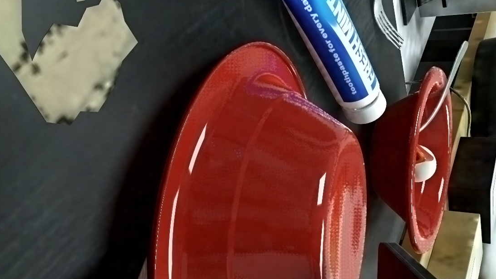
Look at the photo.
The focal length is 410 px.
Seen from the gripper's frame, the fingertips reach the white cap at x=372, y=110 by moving 9.9 centimetres to the right, 5.0 centimetres up and 13.8 centimetres forward.
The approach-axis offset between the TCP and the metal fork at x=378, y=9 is 22.7 centimetres.
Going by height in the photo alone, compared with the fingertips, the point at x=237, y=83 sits higher.
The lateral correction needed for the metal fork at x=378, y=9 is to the right.
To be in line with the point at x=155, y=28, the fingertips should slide 4.5 centimetres to the left.
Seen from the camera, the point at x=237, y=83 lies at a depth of 19.3 centimetres.
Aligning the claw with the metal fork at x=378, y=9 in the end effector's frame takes 13.7 centimetres to the right and 14.1 centimetres up.
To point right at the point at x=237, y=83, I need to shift 0.9 centimetres to the left and 7.0 centimetres up.
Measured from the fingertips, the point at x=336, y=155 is 5.2 centimetres away.
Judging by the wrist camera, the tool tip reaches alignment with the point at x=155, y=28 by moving up.
